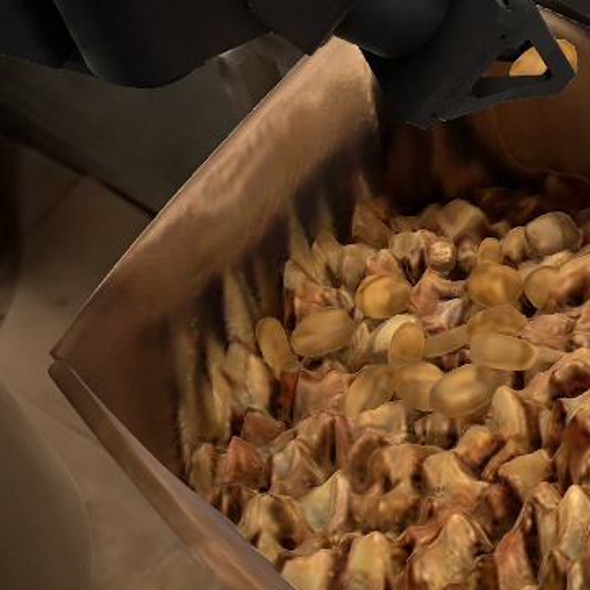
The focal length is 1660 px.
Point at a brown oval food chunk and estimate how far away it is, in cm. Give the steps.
Position in the image: (276, 354)
Edges: (265, 318), (282, 370)
Size in pixels = √((282 − 265)² + (370 − 318)²) = 55 px
Physical size ≈ 3.0 cm
Distance from the camera = focal length × physical size ÷ size in pixels = 1660 × 3.0 ÷ 55 = 90.5 cm
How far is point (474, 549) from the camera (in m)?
0.763
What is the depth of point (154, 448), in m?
0.869
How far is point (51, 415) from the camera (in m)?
1.315
